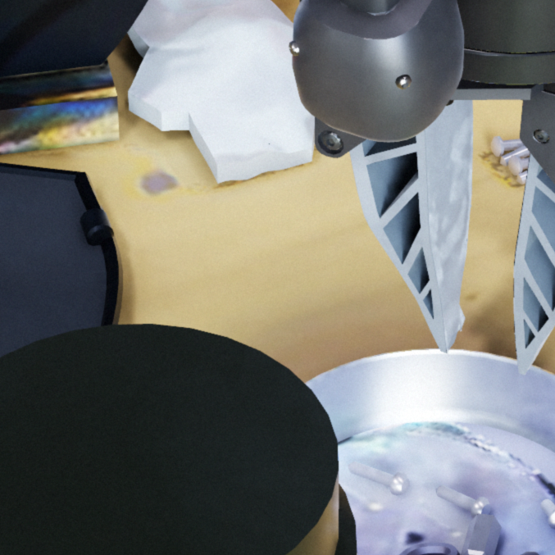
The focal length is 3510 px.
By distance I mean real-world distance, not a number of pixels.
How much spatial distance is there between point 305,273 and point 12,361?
0.942ft

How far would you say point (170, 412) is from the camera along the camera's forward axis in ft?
1.838

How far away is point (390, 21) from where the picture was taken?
2.093 ft

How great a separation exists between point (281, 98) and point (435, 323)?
0.140 m

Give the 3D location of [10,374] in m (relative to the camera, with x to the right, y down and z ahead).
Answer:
(-0.043, 0.016, 0.569)

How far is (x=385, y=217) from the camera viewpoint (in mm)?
746

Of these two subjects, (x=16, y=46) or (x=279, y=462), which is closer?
(x=279, y=462)

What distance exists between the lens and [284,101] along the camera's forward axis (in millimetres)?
891

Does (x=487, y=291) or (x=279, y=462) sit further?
(x=487, y=291)

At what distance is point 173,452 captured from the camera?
0.552 m

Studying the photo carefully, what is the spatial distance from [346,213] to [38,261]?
80 mm

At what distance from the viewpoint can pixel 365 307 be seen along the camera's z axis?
0.844 metres

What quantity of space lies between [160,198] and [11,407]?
31.8 cm

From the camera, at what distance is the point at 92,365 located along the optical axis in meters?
0.570

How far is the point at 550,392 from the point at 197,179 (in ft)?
0.428

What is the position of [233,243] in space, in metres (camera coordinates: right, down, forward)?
(-0.011, -0.008, 0.863)

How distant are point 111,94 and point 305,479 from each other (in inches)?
13.74

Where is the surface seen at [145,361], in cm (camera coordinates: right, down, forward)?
(-2.1, 1.4, 57.1)

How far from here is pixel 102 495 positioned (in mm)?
545

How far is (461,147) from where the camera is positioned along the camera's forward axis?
0.747 m
